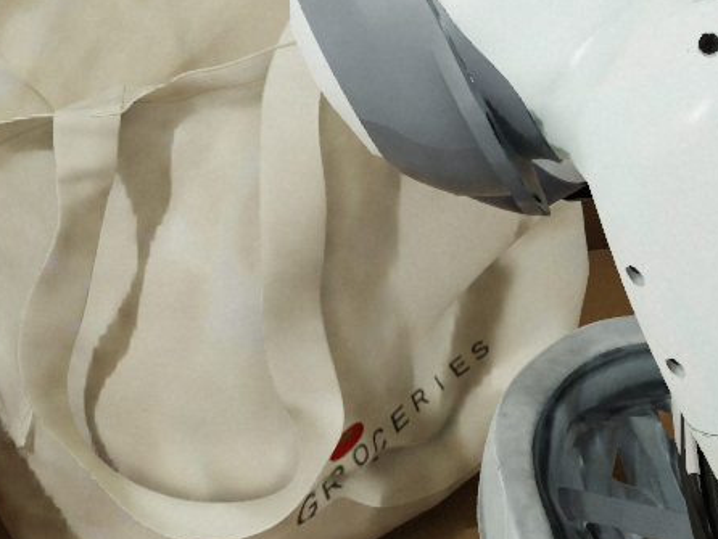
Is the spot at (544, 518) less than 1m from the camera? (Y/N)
N
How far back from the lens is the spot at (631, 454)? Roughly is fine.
2.3m
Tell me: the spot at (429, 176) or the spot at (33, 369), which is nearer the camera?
the spot at (429, 176)
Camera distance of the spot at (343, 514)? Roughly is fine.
2.3m
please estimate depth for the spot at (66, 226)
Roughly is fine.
2.1m
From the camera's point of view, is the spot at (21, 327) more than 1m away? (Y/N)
Y
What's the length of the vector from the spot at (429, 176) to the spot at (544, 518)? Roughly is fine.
0.8m
